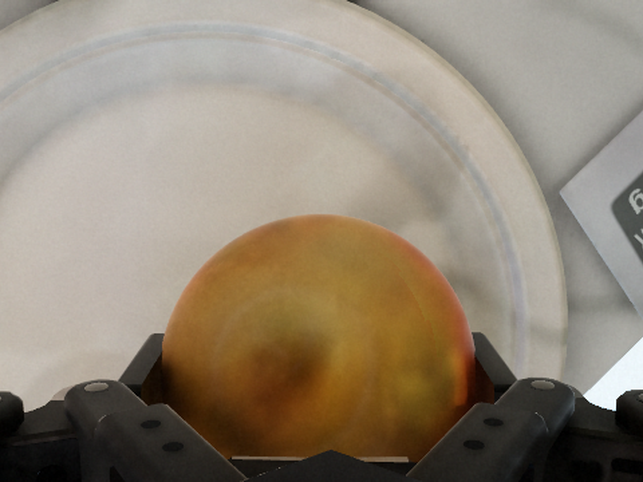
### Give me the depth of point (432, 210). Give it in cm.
About 23.8 centimetres from the camera.

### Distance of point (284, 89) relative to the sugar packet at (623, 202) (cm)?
11.1 centimetres

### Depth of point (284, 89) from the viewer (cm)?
Close to 22.8 centimetres.

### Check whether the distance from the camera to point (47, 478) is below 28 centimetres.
Yes

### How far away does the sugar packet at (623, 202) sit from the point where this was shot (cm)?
About 23.4 centimetres.

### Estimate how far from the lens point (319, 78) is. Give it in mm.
Its depth is about 220 millimetres.

